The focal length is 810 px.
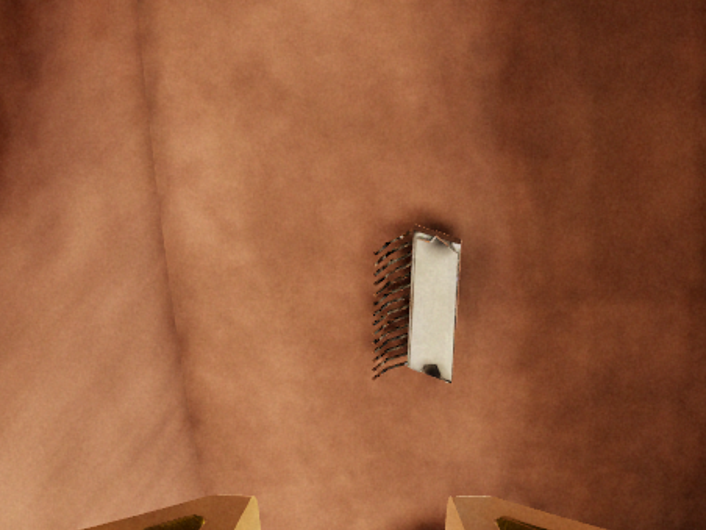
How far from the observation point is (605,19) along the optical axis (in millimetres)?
135

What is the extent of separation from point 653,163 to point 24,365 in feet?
0.381

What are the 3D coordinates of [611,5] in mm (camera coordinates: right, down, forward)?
(46, -45, 133)

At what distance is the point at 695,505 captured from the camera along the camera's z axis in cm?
17.4

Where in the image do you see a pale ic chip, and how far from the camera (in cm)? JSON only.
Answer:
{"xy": [441, 290], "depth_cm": 15.9}

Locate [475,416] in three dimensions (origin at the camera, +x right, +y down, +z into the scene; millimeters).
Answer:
(27, 33, 175)

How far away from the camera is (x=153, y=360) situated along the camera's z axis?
0.171m

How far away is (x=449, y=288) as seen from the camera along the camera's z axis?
0.519 feet

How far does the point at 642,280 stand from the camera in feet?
0.505

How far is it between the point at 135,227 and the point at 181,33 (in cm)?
4.0

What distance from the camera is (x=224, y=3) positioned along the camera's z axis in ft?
0.485

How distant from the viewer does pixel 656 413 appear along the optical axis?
0.166 m

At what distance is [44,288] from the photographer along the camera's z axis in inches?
5.04
